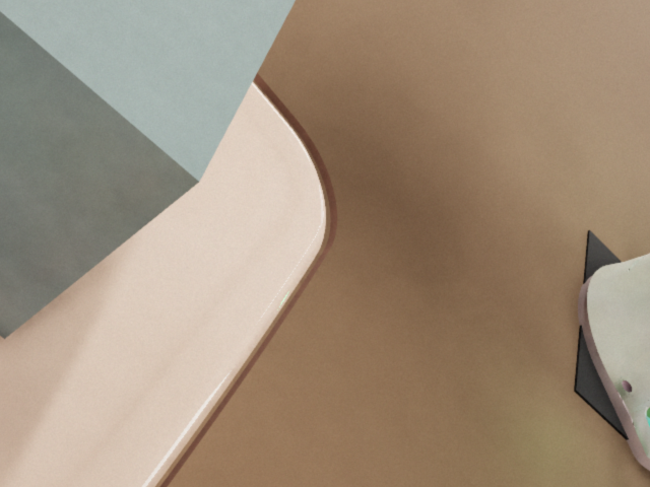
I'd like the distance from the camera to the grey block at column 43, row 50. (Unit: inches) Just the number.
10
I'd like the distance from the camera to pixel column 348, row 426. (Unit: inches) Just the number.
24
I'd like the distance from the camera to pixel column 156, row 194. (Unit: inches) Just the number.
11
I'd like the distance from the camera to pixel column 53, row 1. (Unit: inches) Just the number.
11
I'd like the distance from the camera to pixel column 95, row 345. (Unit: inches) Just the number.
13
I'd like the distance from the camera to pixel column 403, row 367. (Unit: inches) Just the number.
27
